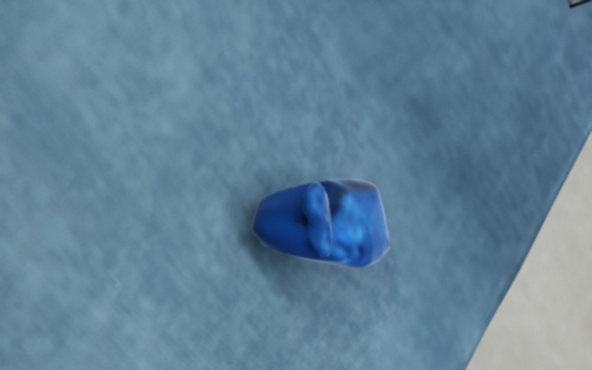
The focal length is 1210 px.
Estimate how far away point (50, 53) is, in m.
0.63
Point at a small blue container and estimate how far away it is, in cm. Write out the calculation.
Location: (292, 220)
Opposite edges: (252, 223), (386, 223)
Apparent size = 386 - 252 = 134 px
Actual size: about 7.6 cm
Distance = focal length * actual size / apparent size = 1210 * 7.6 / 134 = 68.6 cm
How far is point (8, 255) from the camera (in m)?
0.59
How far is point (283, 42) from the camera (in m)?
0.75
